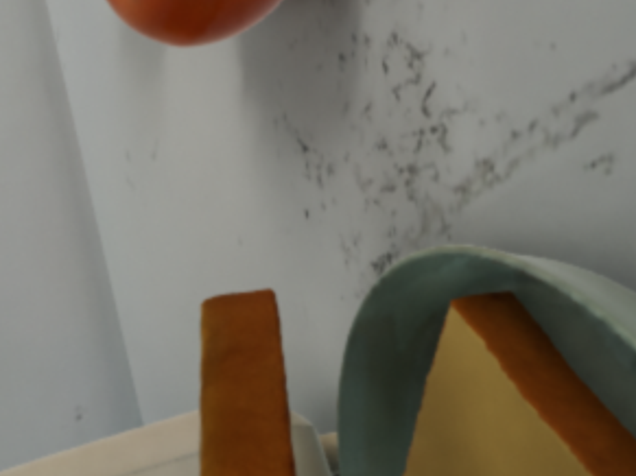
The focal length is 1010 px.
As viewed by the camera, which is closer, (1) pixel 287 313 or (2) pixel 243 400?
(2) pixel 243 400

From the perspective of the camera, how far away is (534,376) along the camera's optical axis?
0.217m

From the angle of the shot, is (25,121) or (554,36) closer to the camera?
(554,36)

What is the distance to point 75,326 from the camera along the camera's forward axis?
67.4cm

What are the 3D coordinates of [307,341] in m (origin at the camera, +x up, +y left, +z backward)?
(-0.038, 0.004, -0.370)

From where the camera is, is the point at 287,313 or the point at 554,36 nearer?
the point at 554,36

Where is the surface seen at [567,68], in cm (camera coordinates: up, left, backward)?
(3.4, -5.0, -20.8)

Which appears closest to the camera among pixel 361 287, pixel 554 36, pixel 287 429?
pixel 287 429

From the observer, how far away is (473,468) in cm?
23.4

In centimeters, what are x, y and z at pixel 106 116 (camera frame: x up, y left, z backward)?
(7.1, 12.4, -58.5)

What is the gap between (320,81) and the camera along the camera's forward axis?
1.027 feet

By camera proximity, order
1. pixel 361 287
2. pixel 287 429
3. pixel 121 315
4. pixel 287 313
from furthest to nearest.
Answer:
pixel 121 315, pixel 287 313, pixel 361 287, pixel 287 429

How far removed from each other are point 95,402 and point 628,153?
0.536 m

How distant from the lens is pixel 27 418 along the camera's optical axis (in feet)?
2.155

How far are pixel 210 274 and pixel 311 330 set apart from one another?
0.109 metres

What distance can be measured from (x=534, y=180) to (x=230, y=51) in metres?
0.180

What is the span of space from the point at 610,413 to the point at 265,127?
0.607ft

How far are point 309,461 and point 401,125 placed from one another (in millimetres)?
117

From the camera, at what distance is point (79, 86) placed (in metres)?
0.634

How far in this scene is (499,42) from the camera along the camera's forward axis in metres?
0.227

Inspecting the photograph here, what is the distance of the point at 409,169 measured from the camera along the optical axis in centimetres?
27.5

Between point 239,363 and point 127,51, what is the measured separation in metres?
0.346

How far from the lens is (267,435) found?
0.181 metres
